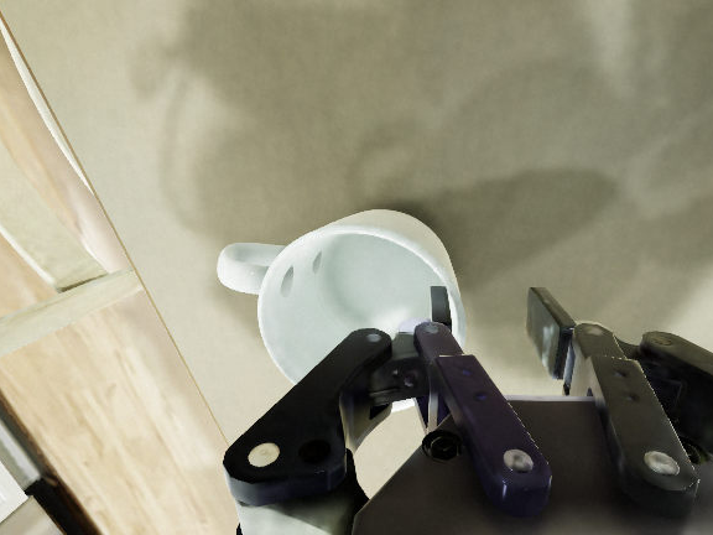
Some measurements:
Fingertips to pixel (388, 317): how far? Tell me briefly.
Approximately 7.9 cm.
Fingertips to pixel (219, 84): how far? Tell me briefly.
Approximately 18.2 cm.
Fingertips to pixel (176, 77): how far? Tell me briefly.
Approximately 20.3 cm.
